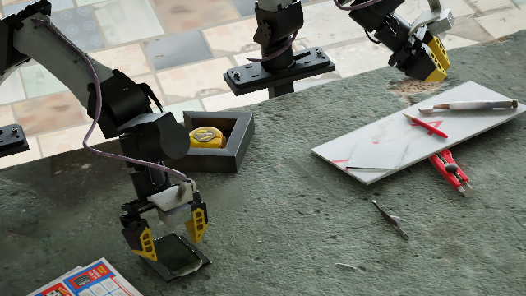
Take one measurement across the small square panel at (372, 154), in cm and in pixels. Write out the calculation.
Actual size ≈ 9.2 cm
Endpoints: (351, 154), (403, 156)
Apparent size = √((403 - 351)² + (156 - 154)²) = 52 px
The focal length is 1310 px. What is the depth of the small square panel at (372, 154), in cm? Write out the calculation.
Depth = focal length × actual size / apparent size = 1310 × 9.2 / 52 = 231.8 cm
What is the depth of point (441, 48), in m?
2.364
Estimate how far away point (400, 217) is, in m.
2.152
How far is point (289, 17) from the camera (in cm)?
251.3
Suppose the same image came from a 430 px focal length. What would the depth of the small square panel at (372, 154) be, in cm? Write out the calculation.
Depth = focal length × actual size / apparent size = 430 × 9.2 / 52 = 76.1 cm
